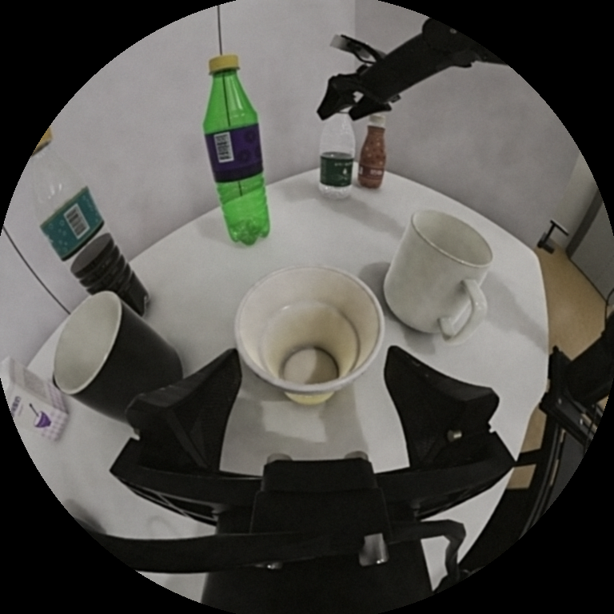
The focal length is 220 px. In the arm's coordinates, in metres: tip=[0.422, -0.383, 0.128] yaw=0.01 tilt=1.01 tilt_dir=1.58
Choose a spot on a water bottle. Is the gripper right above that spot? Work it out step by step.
Water bottle: at (333, 178)
Going straight down, the gripper lands at: (312, 382)
Offset right in the picture ≈ 0.046 m
Offset up in the picture ≈ 0.326 m
Picture right, in the arm's axes = (cos(yaw), sin(yaw)) = (cos(0.01), sin(0.01)) = (1.000, 0.010)
Picture up, in the arm's axes = (-sin(yaw), cos(yaw)) = (-0.010, 1.000)
Move = offset right × picture right + offset up × picture up = 0.046 × (1.000, 0.010) + 0.326 × (-0.010, 1.000) = (0.043, 0.326) m
Target = tip + move = (0.422, -0.383) + (0.043, 0.326) = (0.465, -0.057) m
Length of the move = √(0.043² + 0.326²) = 0.329 m
Lined up (within 0.02 m)? 0.329 ≥ 0.02, so no
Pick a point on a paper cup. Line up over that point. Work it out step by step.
Paper cup: at (299, 334)
Going straight down, the gripper lands at: (312, 382)
Offset right in the picture ≈ -0.009 m
Offset up in the picture ≈ 0.034 m
Picture right, in the arm's axes = (cos(yaw), sin(yaw)) = (cos(0.01), sin(0.01)) = (1.000, 0.010)
Picture up, in the arm's axes = (-sin(yaw), cos(yaw)) = (-0.010, 1.000)
Move = offset right × picture right + offset up × picture up = -0.009 × (1.000, 0.010) + 0.034 × (-0.010, 1.000) = (-0.009, 0.034) m
Target = tip + move = (0.422, -0.383) + (-0.009, 0.034) = (0.413, -0.349) m
Length of the move = √((-0.009)² + 0.034²) = 0.035 m
Lined up to begin with (within 0.02 m)? 0.035 ≥ 0.02, so no
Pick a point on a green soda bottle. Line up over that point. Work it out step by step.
Green soda bottle: at (228, 156)
Going straight down, the gripper lands at: (312, 382)
Offset right in the picture ≈ -0.080 m
Offset up in the picture ≈ 0.178 m
Picture right, in the arm's axes = (cos(yaw), sin(yaw)) = (cos(0.01), sin(0.01)) = (1.000, 0.010)
Picture up, in the arm's axes = (-sin(yaw), cos(yaw)) = (-0.010, 1.000)
Move = offset right × picture right + offset up × picture up = -0.080 × (1.000, 0.010) + 0.178 × (-0.010, 1.000) = (-0.082, 0.177) m
Target = tip + move = (0.422, -0.383) + (-0.082, 0.177) = (0.340, -0.206) m
Length of the move = √((-0.082)² + 0.177²) = 0.195 m
Lined up to begin with (within 0.02 m)? 0.195 ≥ 0.02, so no
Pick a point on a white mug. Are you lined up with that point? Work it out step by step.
White mug: at (436, 300)
Going straight down, the gripper lands at: (312, 382)
Offset right in the picture ≈ 0.104 m
Offset up in the picture ≈ 0.049 m
Picture right, in the arm's axes = (cos(yaw), sin(yaw)) = (cos(0.01), sin(0.01)) = (1.000, 0.010)
Picture up, in the arm's axes = (-sin(yaw), cos(yaw)) = (-0.010, 1.000)
Move = offset right × picture right + offset up × picture up = 0.104 × (1.000, 0.010) + 0.049 × (-0.010, 1.000) = (0.104, 0.050) m
Target = tip + move = (0.422, -0.383) + (0.104, 0.050) = (0.526, -0.333) m
Length of the move = √(0.104² + 0.050²) = 0.115 m
Lined up (within 0.02 m)? 0.115 ≥ 0.02, so no
